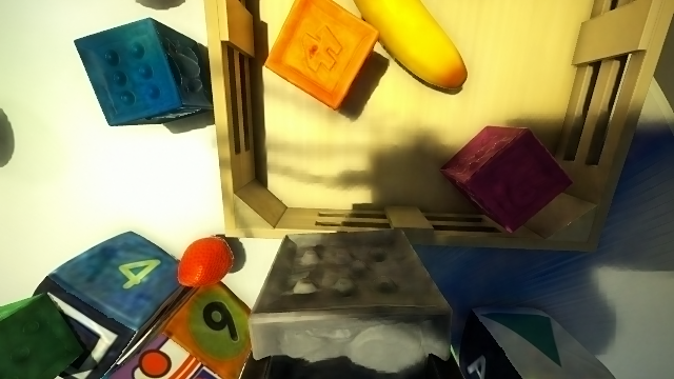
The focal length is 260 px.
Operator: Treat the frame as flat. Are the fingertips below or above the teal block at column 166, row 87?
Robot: In the frame, the fingertips are below the teal block at column 166, row 87.
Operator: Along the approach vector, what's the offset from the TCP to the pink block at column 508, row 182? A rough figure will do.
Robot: The pink block at column 508, row 182: 10 cm.
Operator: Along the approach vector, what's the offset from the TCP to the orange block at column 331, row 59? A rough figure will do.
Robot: The orange block at column 331, row 59: 10 cm.
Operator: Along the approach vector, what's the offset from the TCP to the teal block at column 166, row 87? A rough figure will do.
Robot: The teal block at column 166, row 87: 11 cm.
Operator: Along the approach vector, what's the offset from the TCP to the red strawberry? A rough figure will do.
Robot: The red strawberry: 12 cm.
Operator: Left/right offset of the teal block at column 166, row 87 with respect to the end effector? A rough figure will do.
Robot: It comes to 12 cm to the left.
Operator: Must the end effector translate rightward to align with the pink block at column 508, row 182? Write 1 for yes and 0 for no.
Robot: 1
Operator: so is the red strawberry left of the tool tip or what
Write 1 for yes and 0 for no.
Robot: 1
